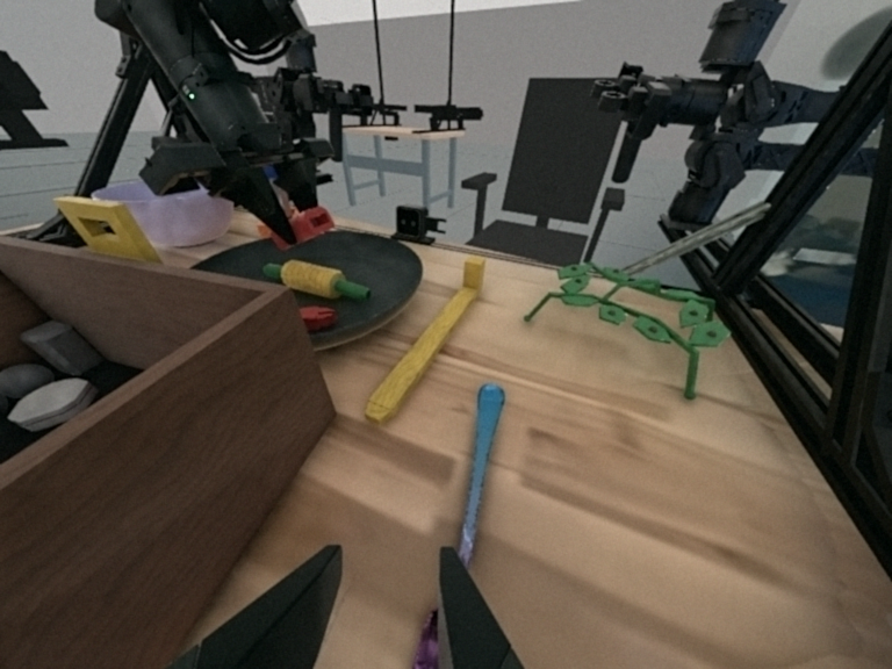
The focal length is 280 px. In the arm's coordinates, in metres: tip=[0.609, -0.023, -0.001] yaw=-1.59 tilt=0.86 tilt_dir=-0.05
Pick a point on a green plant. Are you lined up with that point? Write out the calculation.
Green plant: pixel (646, 325)
Going straight down, the gripper lands at: (405, 606)
Error right in the image ~ 0.187 m
Error up in the image ~ 0.167 m
Image right, in the arm's axes = (cos(yaw), sin(yaw)) = (cos(-1.59), sin(-1.59)) = (-0.019, -1.000)
Image up, in the arm's axes = (-sin(yaw), cos(yaw)) = (1.000, -0.019)
Move = error right * image right + error up * image up = 0.187 * (-0.019, -1.000) + 0.167 * (1.000, -0.019) = (0.163, -0.190) m
Goal = tip + move = (0.609, -0.023) + (0.163, -0.190) = (0.772, -0.213) m
Length of the move = sqrt(0.163**2 + (-0.190)**2) = 0.250 m
Lined up (within 0.02 m)? 0.250 >= 0.02, so no
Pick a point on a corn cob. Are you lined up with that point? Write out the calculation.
Corn cob: pixel (303, 274)
Going straight down, the gripper lands at: (405, 606)
Error right in the image ~ -0.137 m
Error up in the image ~ 0.253 m
Image right, in the arm's axes = (cos(yaw), sin(yaw)) = (cos(-1.59), sin(-1.59)) = (-0.019, -1.000)
Image up, in the arm's axes = (-sin(yaw), cos(yaw)) = (1.000, -0.019)
Move = error right * image right + error up * image up = -0.137 * (-0.019, -1.000) + 0.253 * (1.000, -0.019) = (0.256, 0.132) m
Goal = tip + move = (0.609, -0.023) + (0.256, 0.132) = (0.865, 0.109) m
Length of the move = sqrt(0.256**2 + 0.132**2) = 0.288 m
Lined up (within 0.02 m)? 0.288 >= 0.02, so no
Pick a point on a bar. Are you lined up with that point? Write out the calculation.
Bar: pixel (387, 408)
Going straight down, the gripper lands at: (405, 606)
Error right in the image ~ -0.024 m
Error up in the image ~ 0.101 m
Image right, in the arm's axes = (cos(yaw), sin(yaw)) = (cos(-1.59), sin(-1.59)) = (-0.019, -1.000)
Image up, in the arm's axes = (-sin(yaw), cos(yaw)) = (1.000, -0.019)
Move = error right * image right + error up * image up = -0.024 * (-0.019, -1.000) + 0.101 * (1.000, -0.019) = (0.101, 0.022) m
Goal = tip + move = (0.609, -0.023) + (0.101, 0.022) = (0.710, -0.001) m
Length of the move = sqrt(0.101**2 + 0.022**2) = 0.103 m
Lined up (within 0.02 m)? 0.103 >= 0.02, so no
